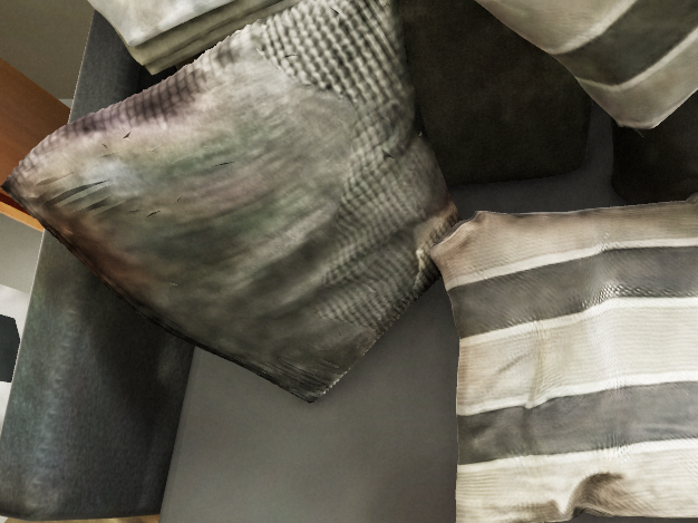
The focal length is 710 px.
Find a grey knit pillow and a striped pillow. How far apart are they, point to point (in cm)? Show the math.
Grey knit pillow: at (244, 197), depth: about 82.6 cm
Striped pillow: at (591, 345), depth: about 83.8 cm
Difference across the image: about 44.2 cm
Depth difference = 83.8 - 82.6 = 1.2 cm
Straight-line distance = sqrt(difference across the image^2 + depth difference^2) = sqrt(44.2^2 + 1.2^2) = 44.2 cm
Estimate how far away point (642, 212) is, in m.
0.889
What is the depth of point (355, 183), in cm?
83.7
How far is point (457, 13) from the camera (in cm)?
80.1
